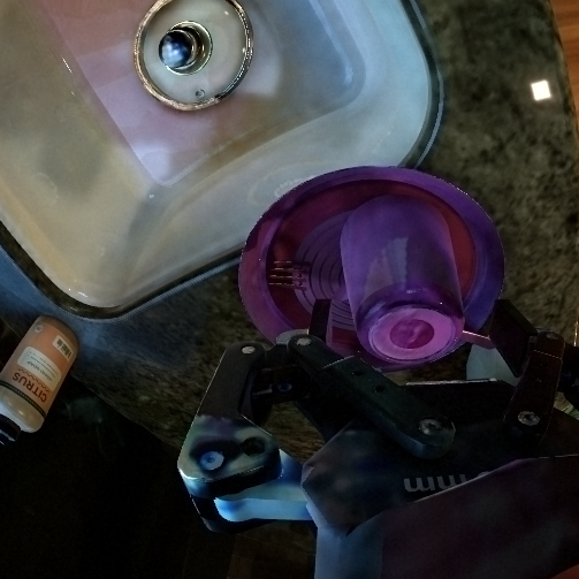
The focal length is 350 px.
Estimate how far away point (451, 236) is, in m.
0.23
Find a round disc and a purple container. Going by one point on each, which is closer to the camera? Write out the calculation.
Round disc: pixel (181, 56), depth ≈ 28.3 cm
Purple container: pixel (414, 284), depth ≈ 16.0 cm
Compare the depths: 16.0 < 28.3
Closer to the camera: purple container
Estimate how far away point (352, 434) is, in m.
0.08
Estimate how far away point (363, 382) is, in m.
0.09
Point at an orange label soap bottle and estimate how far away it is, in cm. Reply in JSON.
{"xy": [29, 379], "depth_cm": 24.2}
